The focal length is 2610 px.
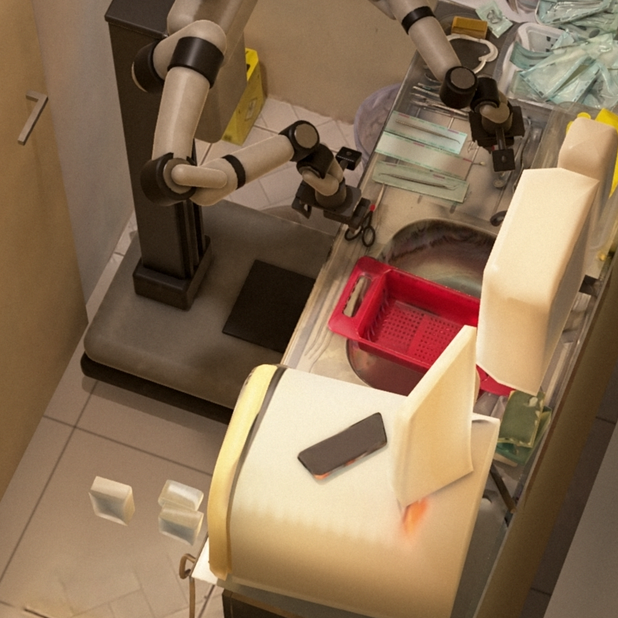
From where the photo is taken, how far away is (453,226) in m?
5.04

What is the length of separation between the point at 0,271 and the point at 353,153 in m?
0.81

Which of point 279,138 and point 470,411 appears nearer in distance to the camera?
point 470,411

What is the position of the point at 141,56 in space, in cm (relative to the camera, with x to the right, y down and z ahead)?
(-30.5, -46.1, 477.0)

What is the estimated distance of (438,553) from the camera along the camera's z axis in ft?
14.30

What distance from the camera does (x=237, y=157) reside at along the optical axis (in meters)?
4.66

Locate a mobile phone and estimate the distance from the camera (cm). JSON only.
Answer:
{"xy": [320, 463], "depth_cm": 440.1}

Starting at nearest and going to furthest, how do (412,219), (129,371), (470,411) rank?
(470,411) → (412,219) → (129,371)

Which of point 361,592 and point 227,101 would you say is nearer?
point 361,592

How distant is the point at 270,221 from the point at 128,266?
336 millimetres

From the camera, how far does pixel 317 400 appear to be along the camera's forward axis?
4471 mm

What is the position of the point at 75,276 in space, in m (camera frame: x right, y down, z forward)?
(-0.516, -0.072, 5.767)

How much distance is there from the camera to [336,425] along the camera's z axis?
4.45 m

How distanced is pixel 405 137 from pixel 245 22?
44.7 cm

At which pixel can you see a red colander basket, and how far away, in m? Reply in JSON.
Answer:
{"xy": [410, 303], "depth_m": 5.015}

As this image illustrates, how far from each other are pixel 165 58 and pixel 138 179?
0.72 metres

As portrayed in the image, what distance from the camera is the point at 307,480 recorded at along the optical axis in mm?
4397

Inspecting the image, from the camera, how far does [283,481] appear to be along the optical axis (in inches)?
173.17

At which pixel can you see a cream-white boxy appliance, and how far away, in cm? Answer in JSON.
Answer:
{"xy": [311, 523], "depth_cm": 439.2}

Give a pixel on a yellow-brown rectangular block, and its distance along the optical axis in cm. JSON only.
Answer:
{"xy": [479, 26], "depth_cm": 522.3}

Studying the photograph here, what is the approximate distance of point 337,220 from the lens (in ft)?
15.99

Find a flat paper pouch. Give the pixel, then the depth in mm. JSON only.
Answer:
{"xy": [429, 161], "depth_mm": 5092}
